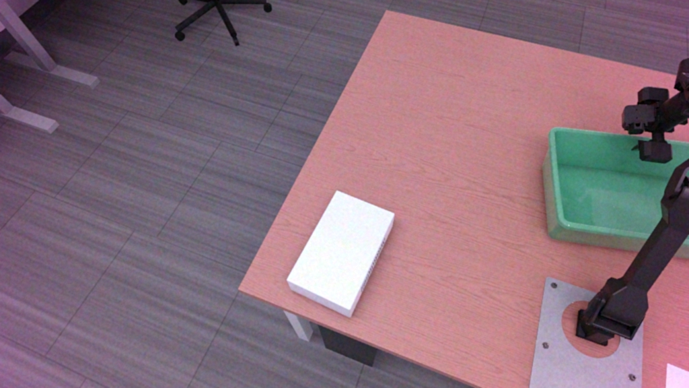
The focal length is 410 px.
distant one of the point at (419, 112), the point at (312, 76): The point at (312, 76)
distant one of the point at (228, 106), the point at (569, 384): The point at (228, 106)
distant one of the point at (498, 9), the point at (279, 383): The point at (498, 9)
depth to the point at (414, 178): 1.15 m
